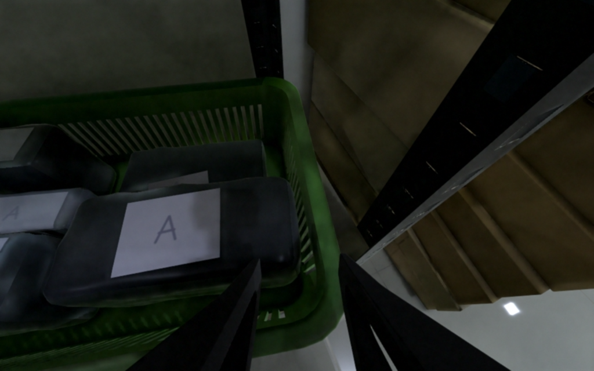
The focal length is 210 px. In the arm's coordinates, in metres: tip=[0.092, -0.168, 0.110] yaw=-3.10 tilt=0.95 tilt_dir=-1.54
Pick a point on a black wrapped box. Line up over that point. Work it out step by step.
Black wrapped box: at (148, 255)
Going straight down, the gripper lands at: (297, 288)
Gap right in the picture ~ -0.107 m
Gap up in the picture ~ 0.017 m
Picture right, in the arm's axes = (cos(yaw), sin(yaw)) = (cos(-3.10), sin(-3.10)) = (-0.999, -0.042)
Picture up, in the arm's axes = (-sin(yaw), cos(yaw)) = (0.042, -0.999)
Move = gap right * picture right + gap up * picture up = -0.107 * (-0.999, -0.042) + 0.017 * (0.042, -0.999) = (0.108, -0.012) m
Goal = tip + move = (0.092, -0.168) + (0.108, -0.012) = (0.200, -0.180) m
Length of the move = sqrt(0.108**2 + (-0.012)**2) = 0.109 m
Lined up to begin with (within 0.02 m)? 0.109 >= 0.02, so no
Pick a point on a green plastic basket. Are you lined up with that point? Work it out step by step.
Green plastic basket: at (314, 298)
Going straight down, the gripper lands at: (297, 288)
Gap right in the picture ~ 0.010 m
Gap up in the picture ~ -0.012 m
Picture right, in the arm's axes = (cos(yaw), sin(yaw)) = (cos(-3.10), sin(-3.10)) = (-0.999, -0.042)
Picture up, in the arm's axes = (-sin(yaw), cos(yaw)) = (0.042, -0.999)
Move = gap right * picture right + gap up * picture up = 0.010 * (-0.999, -0.042) + (-0.012) * (0.042, -0.999) = (-0.010, 0.012) m
Goal = tip + move = (0.092, -0.168) + (-0.010, 0.012) = (0.082, -0.156) m
Length of the move = sqrt((-0.010)**2 + 0.012**2) = 0.016 m
Lined up (within 0.02 m)? 0.016 < 0.02, so yes
